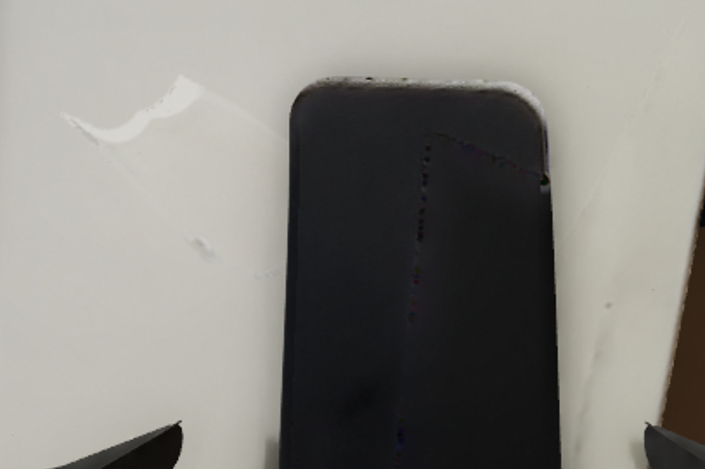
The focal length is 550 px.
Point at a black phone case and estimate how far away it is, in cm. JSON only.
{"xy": [385, 218], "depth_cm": 15.0}
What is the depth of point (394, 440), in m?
0.141
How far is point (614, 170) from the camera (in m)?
0.166
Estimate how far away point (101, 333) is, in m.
0.158
